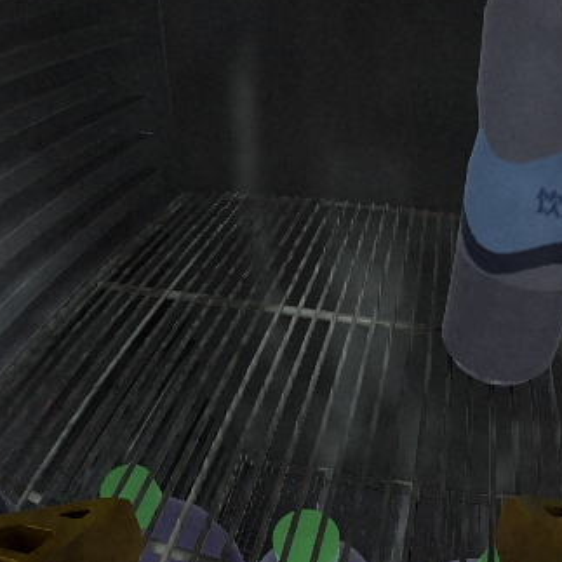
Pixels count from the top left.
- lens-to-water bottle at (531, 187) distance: 5 in
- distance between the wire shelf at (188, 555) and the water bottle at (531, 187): 7 in
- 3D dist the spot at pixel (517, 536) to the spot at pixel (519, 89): 5 in
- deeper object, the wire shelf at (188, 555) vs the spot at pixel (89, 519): the wire shelf at (188, 555)
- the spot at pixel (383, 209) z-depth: 14 in
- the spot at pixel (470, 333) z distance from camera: 7 in
